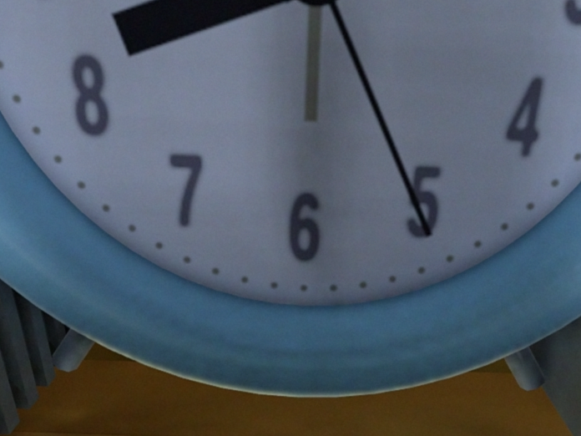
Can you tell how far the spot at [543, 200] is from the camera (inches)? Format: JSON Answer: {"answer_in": 1.9}
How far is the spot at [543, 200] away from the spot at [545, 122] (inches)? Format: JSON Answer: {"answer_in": 0.3}
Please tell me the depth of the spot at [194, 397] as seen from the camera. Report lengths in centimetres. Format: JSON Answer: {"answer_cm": 8.0}
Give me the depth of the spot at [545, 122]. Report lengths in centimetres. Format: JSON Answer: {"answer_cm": 4.6}
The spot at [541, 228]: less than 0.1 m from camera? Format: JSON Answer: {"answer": true}
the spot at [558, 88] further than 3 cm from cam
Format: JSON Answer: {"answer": true}
